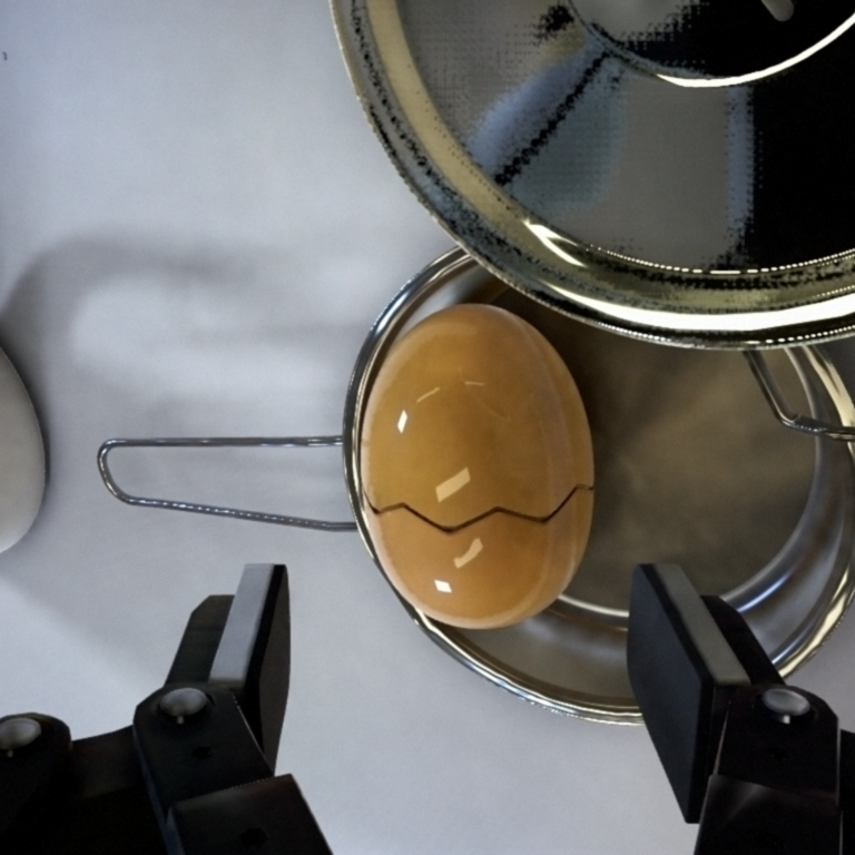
**Question:** to point at the surface at <601, 385> how must the gripper move in left right and up down
**Answer:** 3.1 cm right / 2.4 cm up.

**Question:** Up or down in my own frame, to aim at the egg at <459, 393>?
**Answer:** Up.

**Question:** left/right + up/down from the gripper's centerline to the surface at <389, 174>
**Answer:** 1.1 cm left / 6.4 cm up.

**Question:** From the wrist cam's point of view, where is the surface at <581, 776> relative to the gripper's aim, horizontally and vertically?
**Answer:** 3.4 cm right / 7.3 cm down.

**Question:** Along the gripper's pointing direction, would the surface at <601, 385> lie beyond a 2 cm advance?
**Answer:** Yep.

